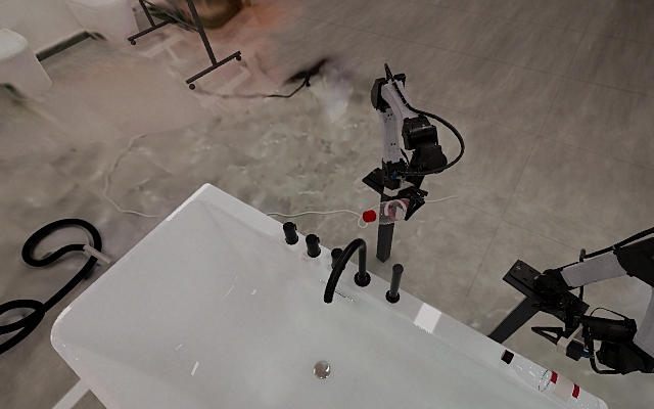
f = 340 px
[request] What distance separates the surface at column 84, row 241 from the camera, in metres? Roughly is fine.
[reply] Roughly 2.0 meters.
[request] What is the distance between the camera and the black hose located at column 35, row 317, in metres? Roughly is fine.
[reply] Roughly 1.7 meters.
[request] Could you estimate how far the black curved tub spout located at column 365, row 280 is from the camera, in metres? Roughly is fine.
[reply] Roughly 1.1 meters.
[request] What is the distance between the camera and the empty bottle located at column 395, row 215, in metres? Roughly is fine.
[reply] Roughly 0.9 meters.
[request] Do you think the surface at column 270, row 405 or the surface at column 447, row 173 is closer to the camera?
[reply] The surface at column 270, row 405.
